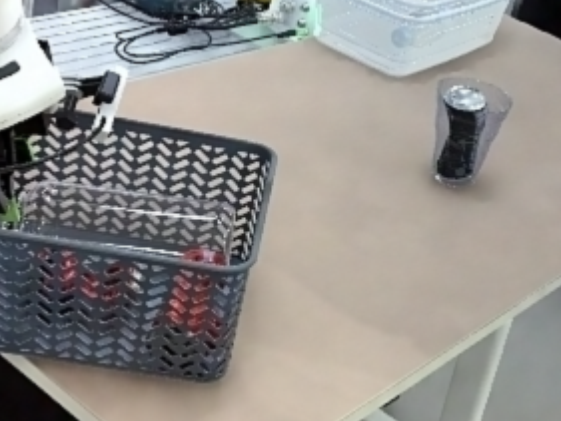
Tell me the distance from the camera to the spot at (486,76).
1.7 m
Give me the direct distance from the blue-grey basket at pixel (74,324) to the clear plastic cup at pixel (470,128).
0.6 m
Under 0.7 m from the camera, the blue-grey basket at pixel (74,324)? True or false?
false
